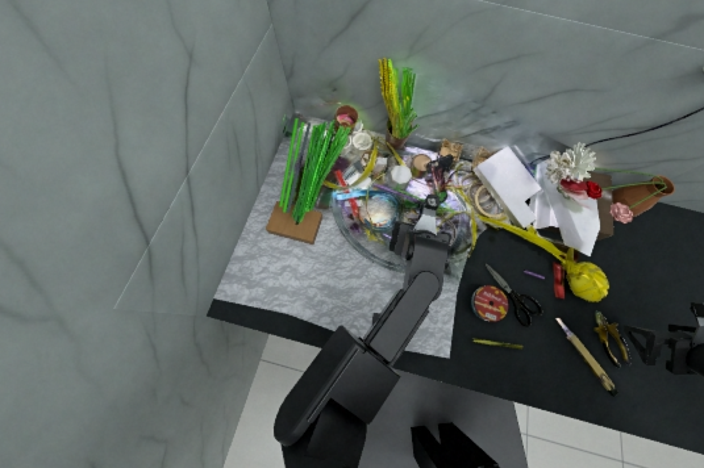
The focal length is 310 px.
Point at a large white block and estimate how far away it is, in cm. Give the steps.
Position in the image: (505, 179)
Opposite edges: (490, 157), (536, 218)
Size in pixels = √((536 − 490)² + (218 − 157)²) = 76 px
Physical size ≈ 19.0 cm
Depth = focal length × physical size / size in pixels = 310 × 19.0 / 76 = 77.5 cm
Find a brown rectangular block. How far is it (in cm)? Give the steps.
Position in the image: (304, 233)
Opposite edges: (271, 216), (318, 228)
Size in pixels = √((318 − 271)² + (228 − 216)²) = 49 px
Physical size ≈ 12.2 cm
Depth = focal length × physical size / size in pixels = 310 × 12.2 / 49 = 77.2 cm
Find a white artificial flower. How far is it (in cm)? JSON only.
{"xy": [565, 164], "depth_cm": 65.4}
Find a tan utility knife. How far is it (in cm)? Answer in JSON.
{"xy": [612, 391], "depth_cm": 67.9}
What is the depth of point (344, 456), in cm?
41.0
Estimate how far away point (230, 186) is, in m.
0.664
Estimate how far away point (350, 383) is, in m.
0.431
